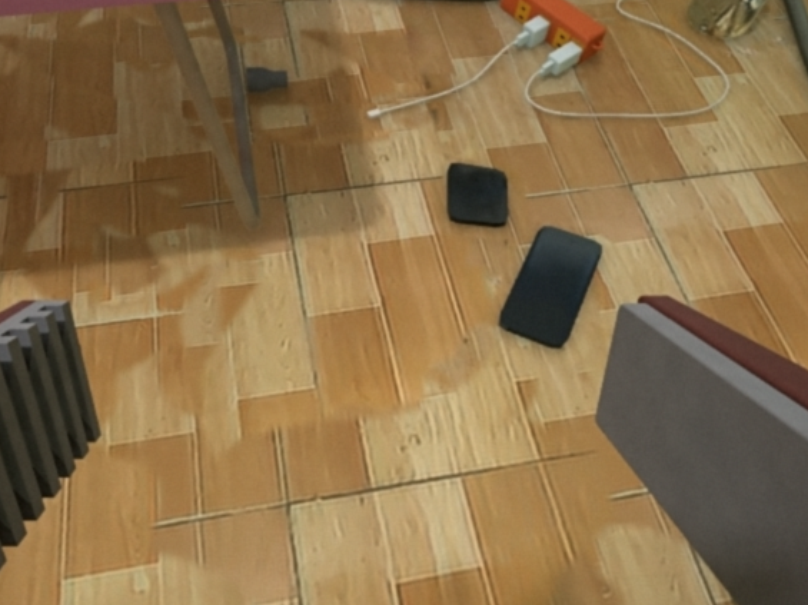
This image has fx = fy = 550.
Across, is the black case at 472,185 bigger than 0.1 meters? Yes or no?
No
